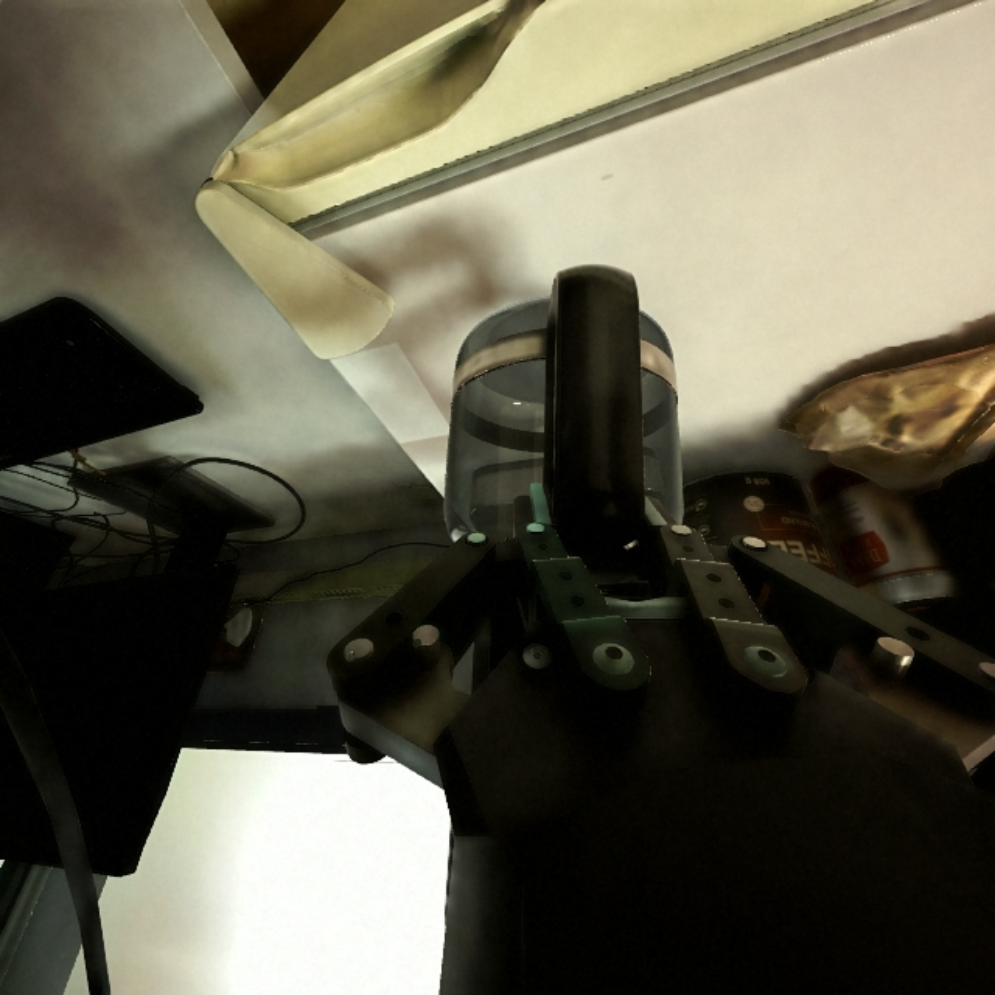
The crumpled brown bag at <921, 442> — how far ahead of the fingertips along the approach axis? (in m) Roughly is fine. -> Something like 0.14 m.
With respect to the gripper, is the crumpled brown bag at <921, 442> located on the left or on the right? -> Looks like right.
